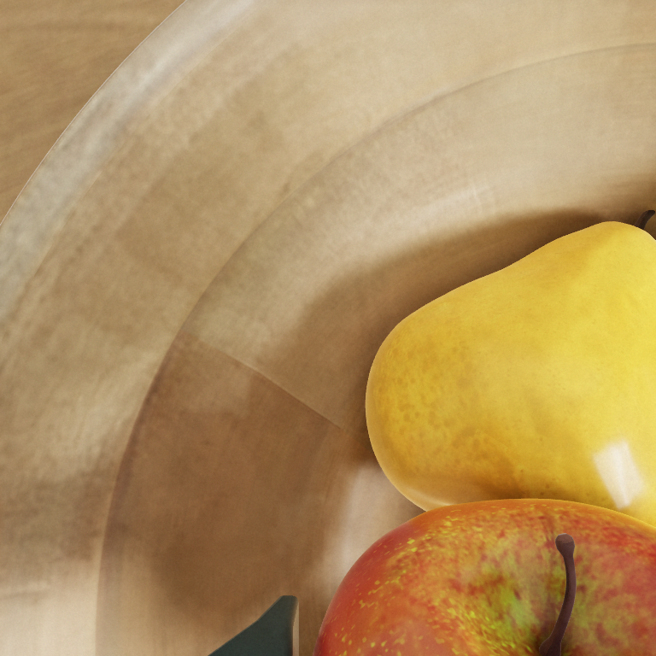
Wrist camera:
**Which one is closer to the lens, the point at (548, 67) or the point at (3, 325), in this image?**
point at (3, 325)

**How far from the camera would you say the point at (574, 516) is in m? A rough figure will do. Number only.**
0.12

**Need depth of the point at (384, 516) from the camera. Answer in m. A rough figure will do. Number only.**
0.20

